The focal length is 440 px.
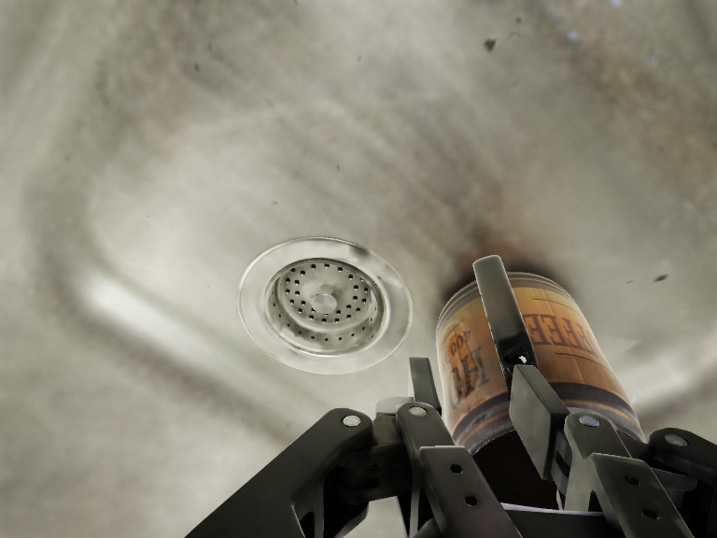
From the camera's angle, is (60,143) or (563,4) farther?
(60,143)

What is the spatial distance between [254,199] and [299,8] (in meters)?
0.101

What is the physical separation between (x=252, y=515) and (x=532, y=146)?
0.209m

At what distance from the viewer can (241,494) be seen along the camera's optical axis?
0.284 feet

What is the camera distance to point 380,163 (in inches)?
9.31

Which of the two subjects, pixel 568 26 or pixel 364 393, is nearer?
pixel 568 26

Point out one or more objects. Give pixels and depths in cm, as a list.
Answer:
- sink strainer (316,290): 32.3 cm

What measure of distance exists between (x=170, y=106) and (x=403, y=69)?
119 millimetres

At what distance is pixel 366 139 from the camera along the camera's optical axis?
22.9cm

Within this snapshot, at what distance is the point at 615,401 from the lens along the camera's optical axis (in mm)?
193

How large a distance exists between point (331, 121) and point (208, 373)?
200mm

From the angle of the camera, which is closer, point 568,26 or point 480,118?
point 568,26

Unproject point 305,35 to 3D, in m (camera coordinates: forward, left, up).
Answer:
(0.203, 0.024, 0.107)

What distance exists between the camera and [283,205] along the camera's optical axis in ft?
0.836

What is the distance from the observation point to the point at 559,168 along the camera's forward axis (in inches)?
9.05

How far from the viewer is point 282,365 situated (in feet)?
1.085

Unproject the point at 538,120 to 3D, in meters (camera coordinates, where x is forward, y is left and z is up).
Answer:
(0.217, -0.089, 0.073)

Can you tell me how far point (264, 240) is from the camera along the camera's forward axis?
270 millimetres
